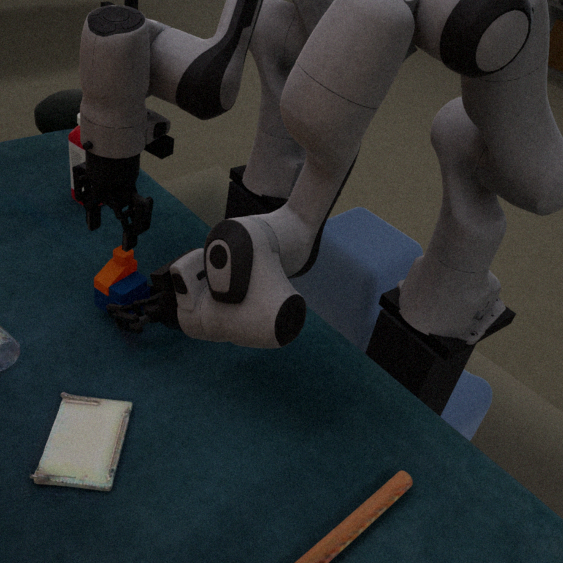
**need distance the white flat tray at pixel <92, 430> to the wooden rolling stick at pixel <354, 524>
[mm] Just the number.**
375

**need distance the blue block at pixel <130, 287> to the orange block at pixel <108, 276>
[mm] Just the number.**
38

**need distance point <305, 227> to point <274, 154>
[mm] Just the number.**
507

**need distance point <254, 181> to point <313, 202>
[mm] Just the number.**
557

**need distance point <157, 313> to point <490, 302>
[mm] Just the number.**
625

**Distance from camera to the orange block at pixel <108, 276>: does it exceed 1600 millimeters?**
nope

